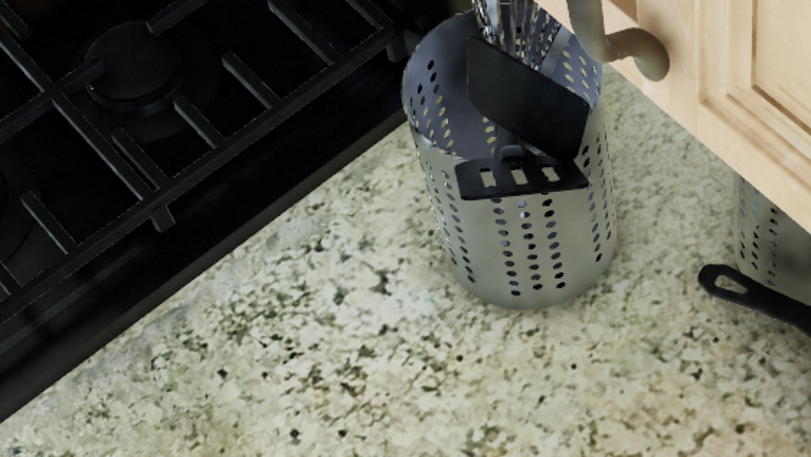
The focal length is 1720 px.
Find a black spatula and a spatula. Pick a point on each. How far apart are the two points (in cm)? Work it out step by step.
Black spatula: pixel (552, 108), depth ≈ 90.9 cm
Spatula: pixel (529, 166), depth ≈ 94.1 cm
Difference in the image plane ≈ 3.1 cm
Depth difference = 94.1 - 90.9 = 3.2 cm
Distance = √(difference in the image plane² + depth difference²) = √(3.1² + 3.2²) = 4.5 cm
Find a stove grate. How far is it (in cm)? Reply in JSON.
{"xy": [15, 302], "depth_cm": 114.2}
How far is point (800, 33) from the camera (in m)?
0.508
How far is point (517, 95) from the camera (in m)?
0.916
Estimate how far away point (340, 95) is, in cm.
126.1
